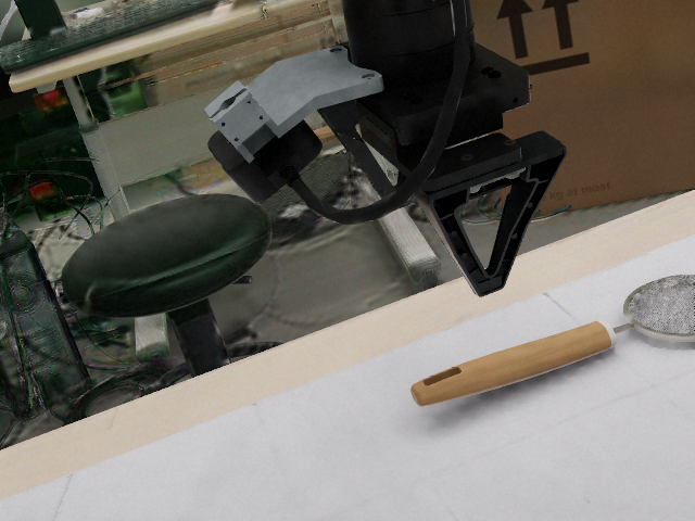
In the real scene, the stool at column 138, row 264 and the surface at column 397, row 152 are separated by 1.0m, point to point.
In the real scene, the surface at column 619, row 42 and the surface at column 463, row 369 are separated by 1.6m, point to point.
In the real scene, the surface at column 662, row 83 and the round metal mesh strainer at column 536, row 353 are separated by 1.6m, point to point.
In the real scene, the surface at column 507, row 116 and the surface at column 213, row 213 are separated by 0.8m, point to point.
The distance between the lens and the round metal mesh strainer at column 536, row 353 is 0.6m.
Measured from the camera, the surface at column 507, row 116 sits behind the stool at column 138, row 264 by 0.7m.
The distance between the lens and the surface at column 662, row 83 is 2.0m.
The surface at column 599, row 192 lies at roughly 2.1m from the camera.
